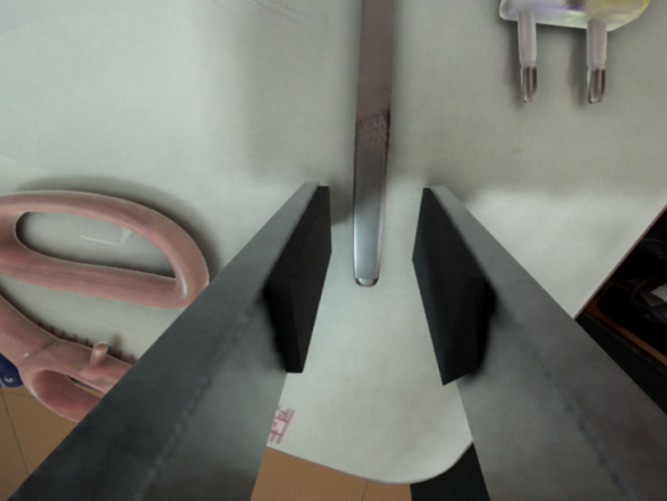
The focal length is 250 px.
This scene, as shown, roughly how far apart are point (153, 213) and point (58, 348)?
0.260 ft

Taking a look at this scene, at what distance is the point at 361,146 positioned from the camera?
0.076 meters

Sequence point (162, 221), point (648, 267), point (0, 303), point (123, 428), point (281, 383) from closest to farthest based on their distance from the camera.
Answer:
point (123, 428) < point (281, 383) < point (162, 221) < point (0, 303) < point (648, 267)

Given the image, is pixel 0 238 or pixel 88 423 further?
pixel 0 238

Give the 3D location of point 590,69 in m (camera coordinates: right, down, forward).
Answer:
(0.070, -0.049, 0.056)

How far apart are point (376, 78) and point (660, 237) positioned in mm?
671

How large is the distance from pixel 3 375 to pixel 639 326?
1.239 metres

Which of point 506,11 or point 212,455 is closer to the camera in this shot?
point 212,455

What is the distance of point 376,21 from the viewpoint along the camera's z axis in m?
0.062

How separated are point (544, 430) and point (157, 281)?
11.4cm

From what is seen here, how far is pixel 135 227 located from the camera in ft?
0.290

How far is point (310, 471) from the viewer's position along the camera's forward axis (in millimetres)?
1397

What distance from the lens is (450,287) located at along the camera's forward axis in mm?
43

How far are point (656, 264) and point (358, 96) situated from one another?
76.6cm

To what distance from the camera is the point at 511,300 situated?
1.18 inches

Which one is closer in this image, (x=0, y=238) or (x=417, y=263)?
(x=417, y=263)

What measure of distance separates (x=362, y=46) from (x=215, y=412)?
0.276 ft

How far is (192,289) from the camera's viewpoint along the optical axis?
9.5 centimetres

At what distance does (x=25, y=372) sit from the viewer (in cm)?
12.4

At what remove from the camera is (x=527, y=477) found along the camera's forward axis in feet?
0.084

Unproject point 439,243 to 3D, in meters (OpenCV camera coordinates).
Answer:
(0.023, -0.002, 0.050)

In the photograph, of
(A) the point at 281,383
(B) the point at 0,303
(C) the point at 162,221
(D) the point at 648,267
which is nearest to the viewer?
(A) the point at 281,383

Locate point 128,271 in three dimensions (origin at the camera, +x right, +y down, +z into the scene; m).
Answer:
(-0.074, 0.007, 0.105)
